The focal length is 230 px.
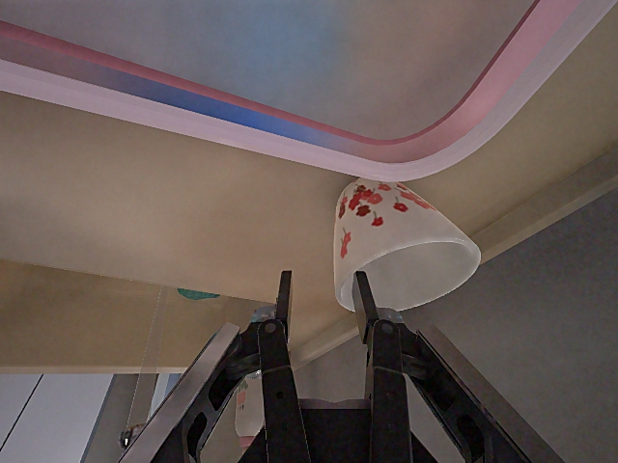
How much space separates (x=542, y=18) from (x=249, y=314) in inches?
19.92

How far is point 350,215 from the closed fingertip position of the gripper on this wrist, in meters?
0.046

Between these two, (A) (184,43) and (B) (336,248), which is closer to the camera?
(A) (184,43)

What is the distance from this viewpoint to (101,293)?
495 millimetres

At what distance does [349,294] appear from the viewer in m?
0.171

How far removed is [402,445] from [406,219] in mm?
95

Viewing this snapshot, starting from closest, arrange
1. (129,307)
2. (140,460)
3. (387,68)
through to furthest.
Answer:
(140,460) → (387,68) → (129,307)

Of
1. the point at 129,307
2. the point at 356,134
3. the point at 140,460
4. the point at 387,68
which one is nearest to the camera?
the point at 140,460

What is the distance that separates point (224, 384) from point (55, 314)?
56.7cm

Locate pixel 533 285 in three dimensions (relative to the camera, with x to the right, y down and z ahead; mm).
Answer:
(223, 54, 229)

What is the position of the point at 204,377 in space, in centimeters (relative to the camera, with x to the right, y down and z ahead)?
(-4.0, 5.5, 8.7)

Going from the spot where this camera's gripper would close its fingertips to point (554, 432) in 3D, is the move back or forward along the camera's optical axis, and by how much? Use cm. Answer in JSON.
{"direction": "forward", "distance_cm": 4.1}

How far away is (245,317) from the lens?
48.5 centimetres

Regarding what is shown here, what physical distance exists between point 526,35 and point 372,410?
0.155m

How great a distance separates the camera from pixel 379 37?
87 mm

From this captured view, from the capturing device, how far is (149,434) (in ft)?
0.239

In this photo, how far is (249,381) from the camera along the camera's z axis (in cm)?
52.7

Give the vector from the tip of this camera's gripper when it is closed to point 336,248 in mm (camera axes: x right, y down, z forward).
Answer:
(10, -20, 4)

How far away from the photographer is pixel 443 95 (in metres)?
0.105

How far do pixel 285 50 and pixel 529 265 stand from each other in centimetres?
29.6

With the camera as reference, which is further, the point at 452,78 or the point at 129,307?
the point at 129,307

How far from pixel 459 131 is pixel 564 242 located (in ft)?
0.657

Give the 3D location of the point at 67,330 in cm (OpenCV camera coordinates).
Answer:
(-46.4, 19.0, 44.1)

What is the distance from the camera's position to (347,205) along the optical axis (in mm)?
166

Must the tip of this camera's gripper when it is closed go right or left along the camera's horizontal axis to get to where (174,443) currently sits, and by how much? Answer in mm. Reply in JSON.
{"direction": "left", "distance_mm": 51}

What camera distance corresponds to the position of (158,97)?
9.3 cm

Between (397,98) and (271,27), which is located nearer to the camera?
(271,27)
